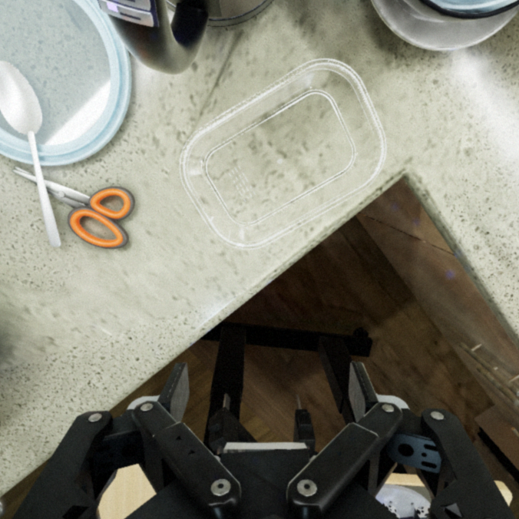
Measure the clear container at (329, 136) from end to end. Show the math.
Actual span: about 19.5 cm
Edge pixels: (196, 209), (372, 103)
Apparent span = sqrt((372 - 196)^2 + (209 - 103)^2) = 205 px
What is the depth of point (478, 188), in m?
0.425
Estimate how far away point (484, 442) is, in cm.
150.8
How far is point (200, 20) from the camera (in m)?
0.324
